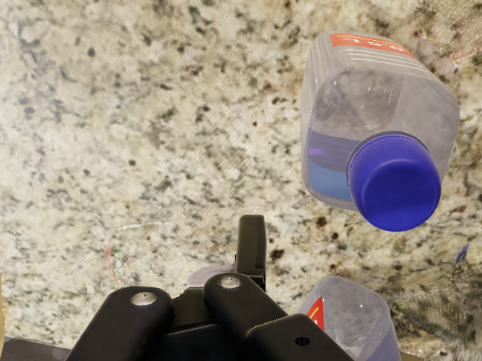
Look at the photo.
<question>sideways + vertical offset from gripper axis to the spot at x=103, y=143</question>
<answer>Left 14.9 centimeters, down 3.0 centimeters.</answer>
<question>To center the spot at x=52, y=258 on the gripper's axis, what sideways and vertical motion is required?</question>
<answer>Left 20.0 centimeters, down 12.0 centimeters.</answer>
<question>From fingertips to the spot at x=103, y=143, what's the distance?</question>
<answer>25.1 centimeters.</answer>
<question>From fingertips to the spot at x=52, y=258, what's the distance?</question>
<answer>31.0 centimeters.</answer>
